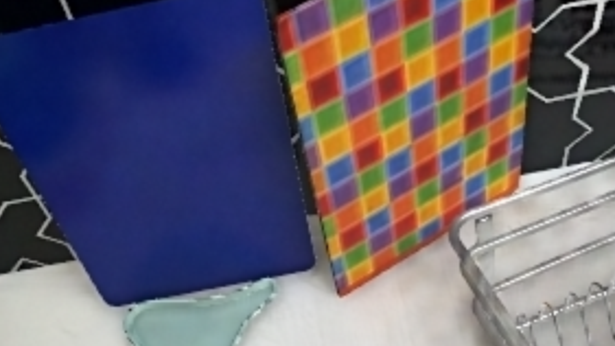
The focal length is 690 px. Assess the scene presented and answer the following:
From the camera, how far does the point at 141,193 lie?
60.8 centimetres

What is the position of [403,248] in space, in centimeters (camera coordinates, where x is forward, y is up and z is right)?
(68.6, -7.6, 9.6)

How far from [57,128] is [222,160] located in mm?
135

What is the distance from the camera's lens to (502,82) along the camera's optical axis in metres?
0.620

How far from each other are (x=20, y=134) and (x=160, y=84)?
122 millimetres

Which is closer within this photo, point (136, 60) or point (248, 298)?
point (136, 60)

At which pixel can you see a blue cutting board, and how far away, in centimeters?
[167,147], 57.8 centimeters

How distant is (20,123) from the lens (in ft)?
1.790

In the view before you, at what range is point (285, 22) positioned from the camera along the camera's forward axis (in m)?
0.462

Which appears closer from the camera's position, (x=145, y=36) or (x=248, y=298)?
(x=145, y=36)

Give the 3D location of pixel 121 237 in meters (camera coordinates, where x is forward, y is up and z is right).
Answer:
(0.640, -0.060, -0.174)

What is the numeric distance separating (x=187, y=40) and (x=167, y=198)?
6.30 inches

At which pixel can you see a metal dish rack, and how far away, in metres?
[482, 281], 0.518 metres

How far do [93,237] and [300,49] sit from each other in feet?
0.945

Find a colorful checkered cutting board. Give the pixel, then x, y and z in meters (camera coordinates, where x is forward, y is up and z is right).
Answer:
[388,97], at (0.553, 0.060, 0.065)

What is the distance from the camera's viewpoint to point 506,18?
576mm

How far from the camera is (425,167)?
0.631 meters

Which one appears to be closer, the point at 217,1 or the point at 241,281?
the point at 217,1

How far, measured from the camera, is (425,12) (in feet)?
1.718

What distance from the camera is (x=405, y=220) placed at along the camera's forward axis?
66.0 centimetres
